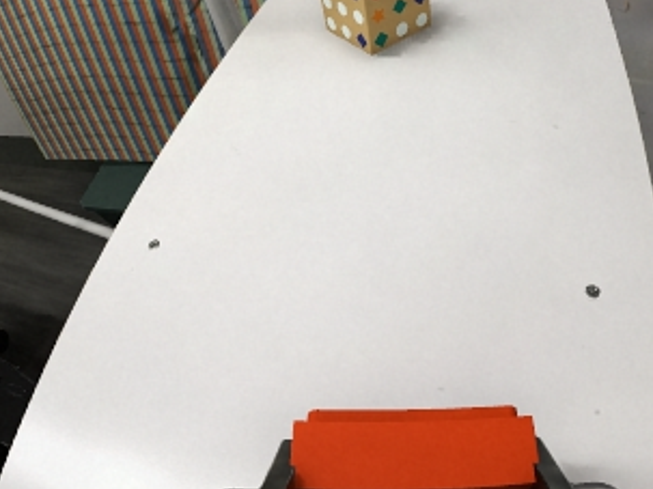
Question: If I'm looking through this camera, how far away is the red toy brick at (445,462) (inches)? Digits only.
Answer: 4.9

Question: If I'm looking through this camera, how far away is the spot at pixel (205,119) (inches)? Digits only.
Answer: 13.5

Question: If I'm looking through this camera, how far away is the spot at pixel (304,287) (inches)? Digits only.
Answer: 9.7

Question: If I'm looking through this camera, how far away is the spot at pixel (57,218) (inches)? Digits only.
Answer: 61.5

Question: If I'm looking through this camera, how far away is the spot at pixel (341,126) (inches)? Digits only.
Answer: 12.3

